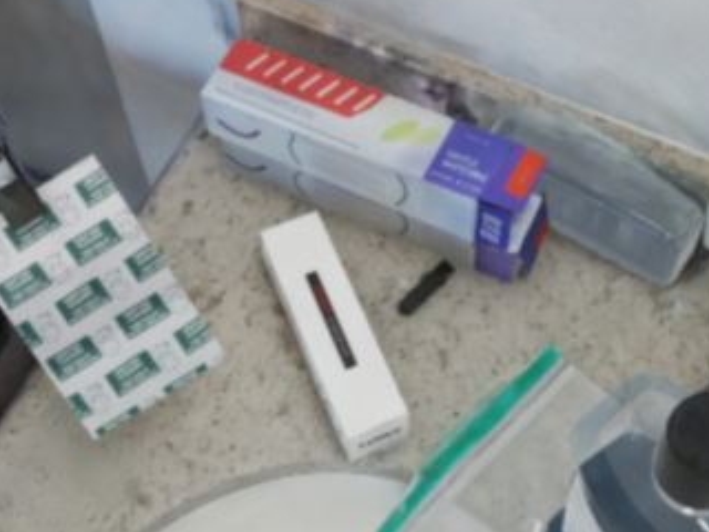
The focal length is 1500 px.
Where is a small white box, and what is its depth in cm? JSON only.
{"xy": [337, 322], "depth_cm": 94.2}
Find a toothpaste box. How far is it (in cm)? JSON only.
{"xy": [278, 89], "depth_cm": 96.9}
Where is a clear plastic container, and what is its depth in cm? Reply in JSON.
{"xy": [625, 187], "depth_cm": 95.1}
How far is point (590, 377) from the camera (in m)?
0.959
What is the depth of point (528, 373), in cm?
95.7
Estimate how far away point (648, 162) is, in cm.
94.6
